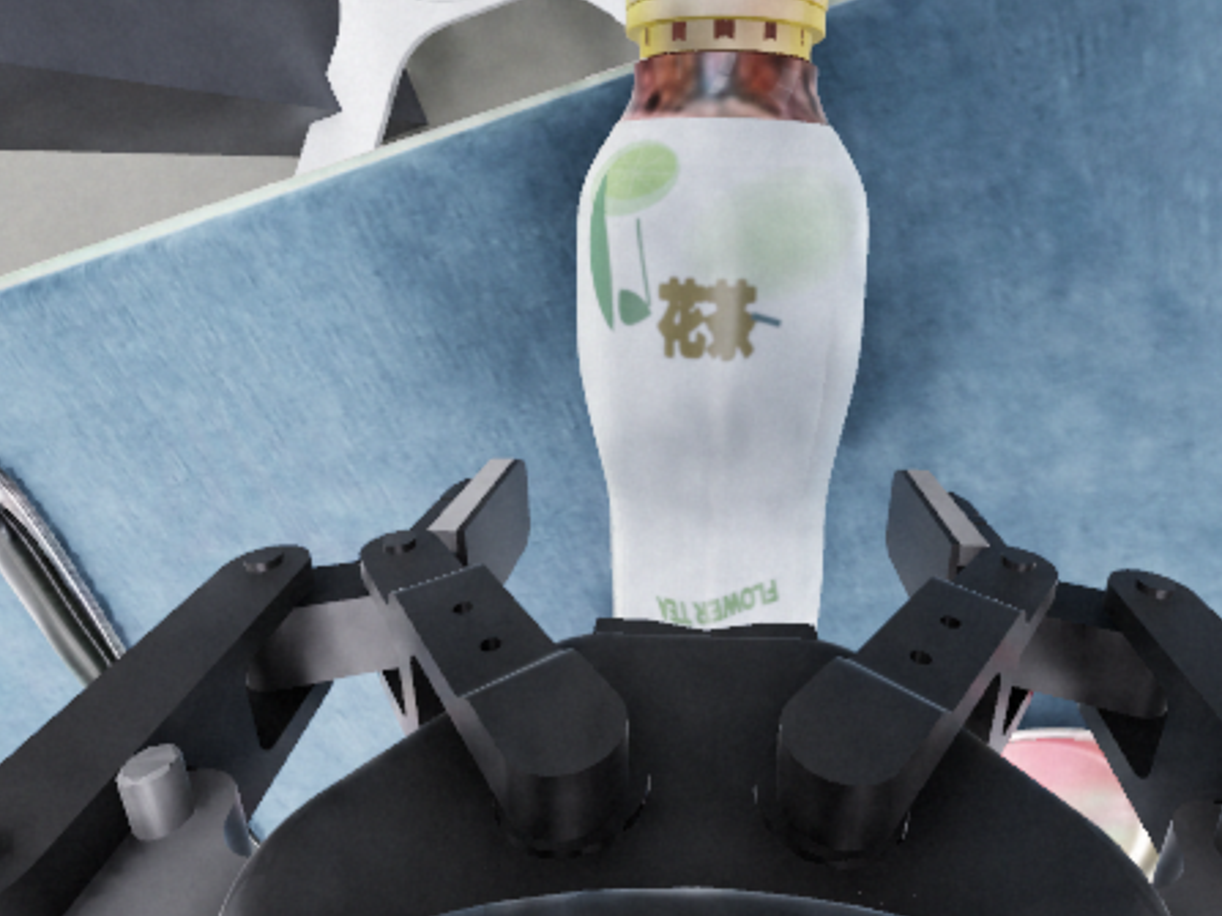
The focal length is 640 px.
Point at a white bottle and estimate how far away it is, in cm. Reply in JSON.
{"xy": [734, 263], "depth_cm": 11.1}
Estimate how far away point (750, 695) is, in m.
0.075
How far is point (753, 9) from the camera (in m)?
0.108
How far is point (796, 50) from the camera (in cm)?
11.8
